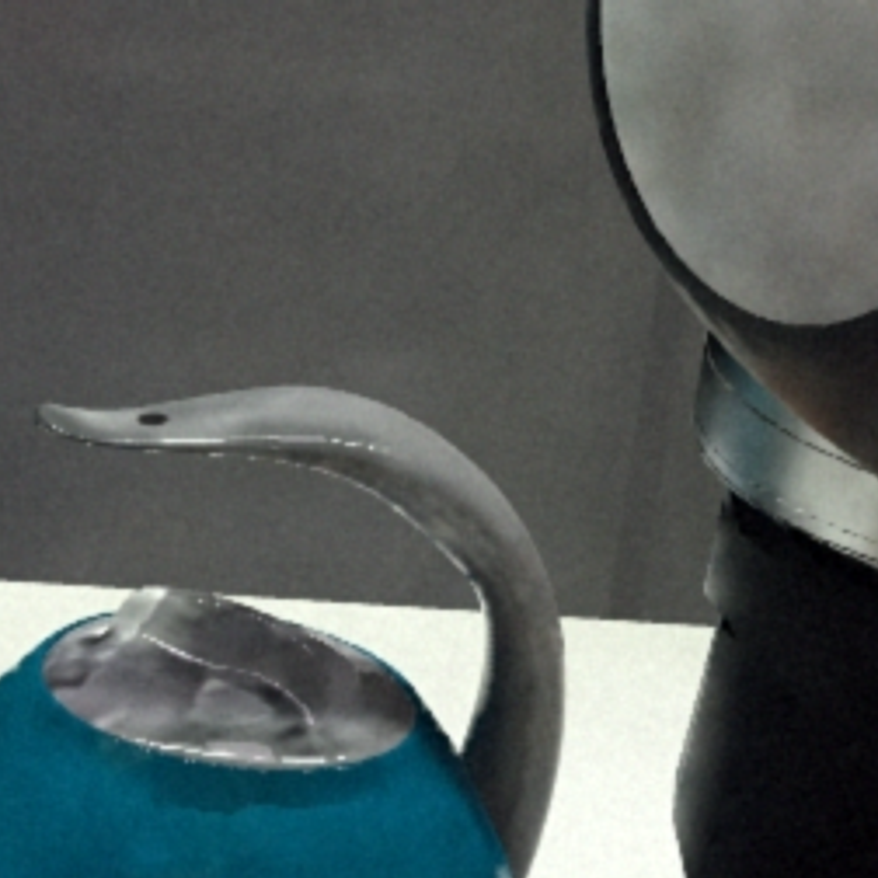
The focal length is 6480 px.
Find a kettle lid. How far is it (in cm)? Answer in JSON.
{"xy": [266, 702], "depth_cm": 112.9}
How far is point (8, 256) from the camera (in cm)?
183.4
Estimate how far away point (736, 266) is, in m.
0.676
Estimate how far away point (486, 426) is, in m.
1.893
